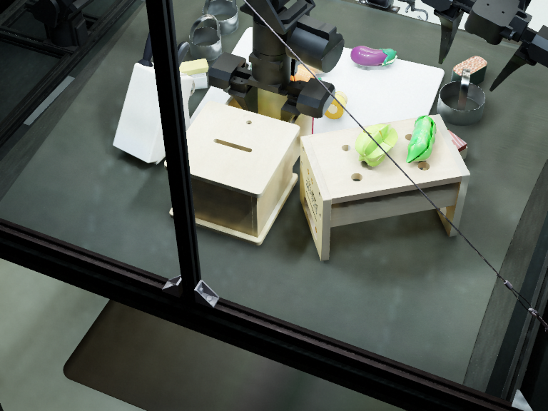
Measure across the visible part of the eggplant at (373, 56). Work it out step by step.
True span ≈ 7.5 cm
Edge pixels: (350, 54), (393, 58)
Apparent span = √((393 − 350)² + (58 − 54)²) = 43 px
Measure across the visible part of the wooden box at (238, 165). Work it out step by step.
True span ≈ 18.6 cm
Edge pixels: (219, 234), (254, 112)
Apparent span = √((254 − 219)² + (234 − 112)²) = 127 px
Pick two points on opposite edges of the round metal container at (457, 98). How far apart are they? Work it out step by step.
True span ≈ 8.2 cm
Edge pixels: (449, 82), (472, 124)
Apparent span = √((472 − 449)² + (124 − 82)²) = 48 px
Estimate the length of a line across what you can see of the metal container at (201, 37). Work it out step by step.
True span ≈ 5.8 cm
Edge pixels: (189, 38), (221, 37)
Apparent span = √((221 − 189)² + (38 − 37)²) = 32 px
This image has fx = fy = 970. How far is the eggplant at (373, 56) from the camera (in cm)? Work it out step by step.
Depth = focal length × true span ÷ apparent span = 970 × 7.5 ÷ 43 = 169.2 cm
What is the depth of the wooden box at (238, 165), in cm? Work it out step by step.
Depth = focal length × true span ÷ apparent span = 970 × 18.6 ÷ 127 = 142.1 cm
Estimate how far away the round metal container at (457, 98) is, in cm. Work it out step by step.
Depth = focal length × true span ÷ apparent span = 970 × 8.2 ÷ 48 = 165.7 cm
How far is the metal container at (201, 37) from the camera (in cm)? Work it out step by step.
Depth = focal length × true span ÷ apparent span = 970 × 5.8 ÷ 32 = 175.8 cm
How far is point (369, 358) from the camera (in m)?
1.261
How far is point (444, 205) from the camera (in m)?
1.365
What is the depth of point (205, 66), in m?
1.623
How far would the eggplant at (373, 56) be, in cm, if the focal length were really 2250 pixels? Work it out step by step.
Depth = focal length × true span ÷ apparent span = 2250 × 7.5 ÷ 43 = 392.4 cm
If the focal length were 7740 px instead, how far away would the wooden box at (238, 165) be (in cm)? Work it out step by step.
Depth = focal length × true span ÷ apparent span = 7740 × 18.6 ÷ 127 = 1133.6 cm
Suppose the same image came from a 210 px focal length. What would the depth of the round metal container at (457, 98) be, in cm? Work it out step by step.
Depth = focal length × true span ÷ apparent span = 210 × 8.2 ÷ 48 = 35.9 cm
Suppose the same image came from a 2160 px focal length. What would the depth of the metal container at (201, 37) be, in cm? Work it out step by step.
Depth = focal length × true span ÷ apparent span = 2160 × 5.8 ÷ 32 = 391.5 cm
